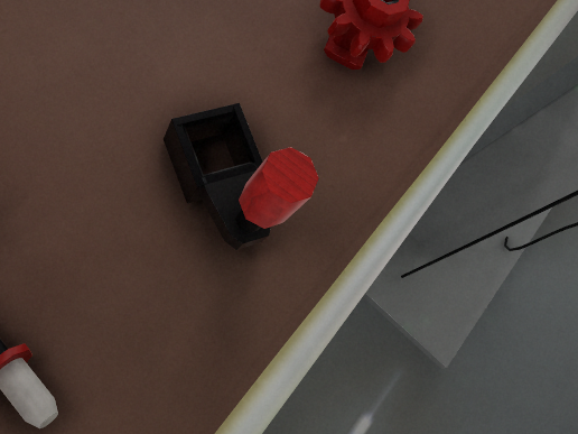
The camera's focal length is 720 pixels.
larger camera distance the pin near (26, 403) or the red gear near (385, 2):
the red gear
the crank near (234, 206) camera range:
33.9 cm
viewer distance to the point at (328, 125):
39.9 cm
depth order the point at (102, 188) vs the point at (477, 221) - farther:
the point at (477, 221)
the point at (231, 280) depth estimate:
35.5 cm
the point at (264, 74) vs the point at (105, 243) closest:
the point at (105, 243)
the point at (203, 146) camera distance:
37.1 cm
